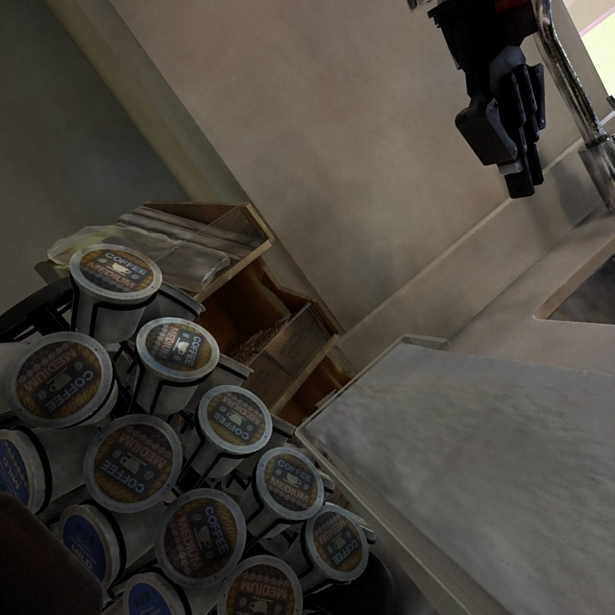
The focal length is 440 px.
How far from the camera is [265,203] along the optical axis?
0.593 m

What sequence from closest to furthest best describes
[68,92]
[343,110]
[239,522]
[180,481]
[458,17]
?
[239,522], [180,481], [458,17], [343,110], [68,92]

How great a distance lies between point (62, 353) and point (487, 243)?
611mm

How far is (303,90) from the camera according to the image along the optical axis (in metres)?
0.603

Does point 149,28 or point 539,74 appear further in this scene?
point 149,28

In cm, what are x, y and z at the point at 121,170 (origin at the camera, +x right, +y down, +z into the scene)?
(-38.8, -28.5, 92.4)

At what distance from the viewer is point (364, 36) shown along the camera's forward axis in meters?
0.627

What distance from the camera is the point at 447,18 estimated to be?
349 mm

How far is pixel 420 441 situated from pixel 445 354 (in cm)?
6.5

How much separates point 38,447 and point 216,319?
406 millimetres

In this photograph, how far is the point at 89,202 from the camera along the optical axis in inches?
35.74

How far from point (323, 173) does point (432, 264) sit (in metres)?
0.209

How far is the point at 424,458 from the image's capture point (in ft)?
0.578

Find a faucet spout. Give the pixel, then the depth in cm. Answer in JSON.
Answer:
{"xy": [543, 14], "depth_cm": 59.2}

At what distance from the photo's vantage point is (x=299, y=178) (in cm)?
60.6

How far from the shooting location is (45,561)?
0.248 ft

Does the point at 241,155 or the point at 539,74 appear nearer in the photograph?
the point at 539,74

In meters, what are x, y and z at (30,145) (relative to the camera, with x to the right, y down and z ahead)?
(-0.546, -0.320, 0.873)
